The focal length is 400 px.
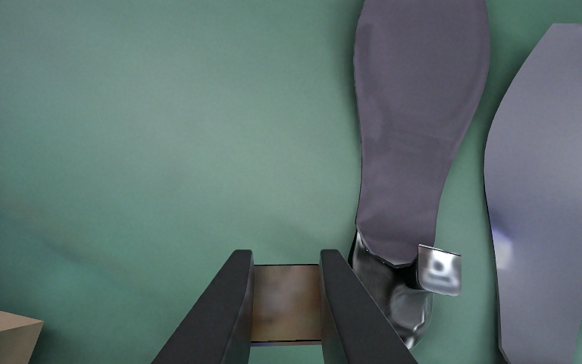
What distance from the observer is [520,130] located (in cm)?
22.0

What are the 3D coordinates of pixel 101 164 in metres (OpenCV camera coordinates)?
(-0.093, -0.009, 0.198)

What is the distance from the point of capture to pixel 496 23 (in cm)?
24.5

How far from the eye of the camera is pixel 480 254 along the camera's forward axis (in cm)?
21.5

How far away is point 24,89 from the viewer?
0.200 m

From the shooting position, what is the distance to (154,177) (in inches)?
7.87

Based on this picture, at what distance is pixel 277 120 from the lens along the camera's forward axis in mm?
214

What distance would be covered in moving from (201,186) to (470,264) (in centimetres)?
14.6

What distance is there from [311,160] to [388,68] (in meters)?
0.066

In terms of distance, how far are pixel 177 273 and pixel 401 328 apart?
0.106m

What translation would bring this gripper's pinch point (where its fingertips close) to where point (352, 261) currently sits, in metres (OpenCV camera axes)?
(0.032, 0.019, 0.102)

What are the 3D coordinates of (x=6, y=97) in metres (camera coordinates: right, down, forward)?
(-0.140, -0.041, 0.198)

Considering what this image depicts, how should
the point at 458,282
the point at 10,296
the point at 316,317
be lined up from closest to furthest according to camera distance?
the point at 316,317 → the point at 458,282 → the point at 10,296

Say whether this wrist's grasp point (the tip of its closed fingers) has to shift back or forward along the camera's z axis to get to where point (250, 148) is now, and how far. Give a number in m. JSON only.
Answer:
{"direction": "forward", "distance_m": 0.115}

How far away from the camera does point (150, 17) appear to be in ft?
0.709

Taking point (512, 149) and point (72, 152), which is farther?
point (512, 149)

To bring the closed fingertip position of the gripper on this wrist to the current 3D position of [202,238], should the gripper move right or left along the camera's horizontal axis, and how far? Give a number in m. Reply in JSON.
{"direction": "left", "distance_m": 0.041}

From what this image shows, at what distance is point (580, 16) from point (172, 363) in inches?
12.19

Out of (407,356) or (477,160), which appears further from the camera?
(477,160)

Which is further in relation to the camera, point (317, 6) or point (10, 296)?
point (317, 6)

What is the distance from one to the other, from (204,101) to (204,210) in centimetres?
5.7

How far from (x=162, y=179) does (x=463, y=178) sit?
6.32 inches

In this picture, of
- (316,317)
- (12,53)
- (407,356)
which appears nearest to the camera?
(407,356)

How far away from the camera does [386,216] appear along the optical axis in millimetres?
210

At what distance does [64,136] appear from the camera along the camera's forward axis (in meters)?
0.198

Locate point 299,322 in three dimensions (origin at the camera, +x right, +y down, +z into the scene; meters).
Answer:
(0.002, 0.031, 0.090)

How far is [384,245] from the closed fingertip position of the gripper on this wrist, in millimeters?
115
